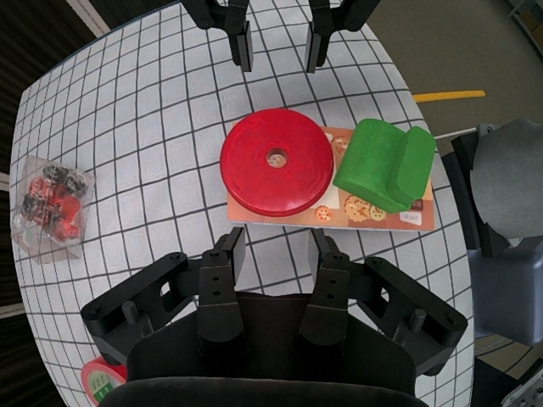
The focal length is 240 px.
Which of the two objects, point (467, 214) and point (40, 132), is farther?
point (40, 132)

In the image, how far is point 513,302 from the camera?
0.26m

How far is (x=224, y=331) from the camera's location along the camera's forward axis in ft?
0.18

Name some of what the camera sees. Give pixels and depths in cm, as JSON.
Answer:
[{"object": "green toy block", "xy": [378, 179], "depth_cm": 17.5}, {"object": "red round disc", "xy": [253, 137], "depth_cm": 19.9}]

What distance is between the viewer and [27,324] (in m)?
0.51

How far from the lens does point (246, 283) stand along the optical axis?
0.24m

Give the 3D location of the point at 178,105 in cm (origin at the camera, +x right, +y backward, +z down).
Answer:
(-11.8, -27.3, -12.4)

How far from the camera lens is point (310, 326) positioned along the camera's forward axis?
56mm

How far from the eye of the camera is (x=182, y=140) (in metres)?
0.27

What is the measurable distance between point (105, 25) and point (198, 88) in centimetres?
73.1

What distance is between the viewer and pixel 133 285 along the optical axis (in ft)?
0.26

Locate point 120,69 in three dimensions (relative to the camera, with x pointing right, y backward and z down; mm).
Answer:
(-237, -286, -210)

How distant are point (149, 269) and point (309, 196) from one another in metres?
0.13

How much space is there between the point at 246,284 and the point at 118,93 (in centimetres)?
32.0

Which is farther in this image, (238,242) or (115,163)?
(115,163)

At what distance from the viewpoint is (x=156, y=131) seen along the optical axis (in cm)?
26.9

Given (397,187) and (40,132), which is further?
(40,132)

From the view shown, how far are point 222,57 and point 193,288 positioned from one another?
11.74 inches
